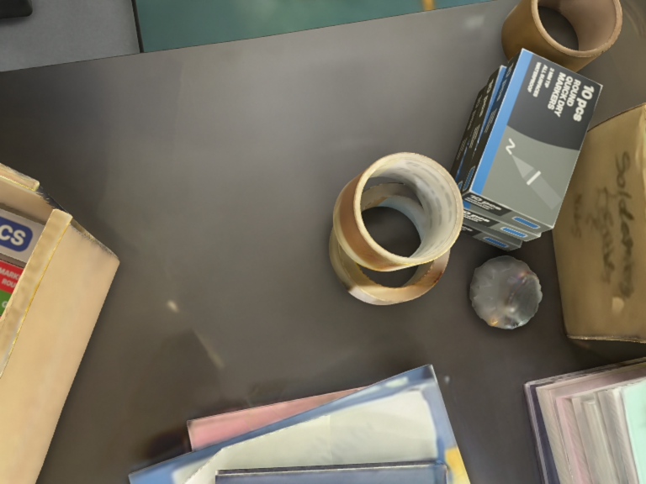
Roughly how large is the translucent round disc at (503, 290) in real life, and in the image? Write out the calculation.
True size ~ 6.5 cm
Edge pixels: (486, 261), (524, 323)
Size in pixels = sqrt((524 - 486)**2 + (323 - 261)**2) = 73 px
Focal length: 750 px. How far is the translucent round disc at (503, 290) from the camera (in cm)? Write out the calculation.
Depth = focal length * true size / size in pixels = 750 * 6.5 / 73 = 66.8 cm
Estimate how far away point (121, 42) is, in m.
1.26
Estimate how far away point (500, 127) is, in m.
0.62
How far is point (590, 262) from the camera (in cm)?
64.1
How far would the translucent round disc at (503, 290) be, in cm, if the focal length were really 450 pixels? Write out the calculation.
Depth = focal length * true size / size in pixels = 450 * 6.5 / 73 = 40.1 cm
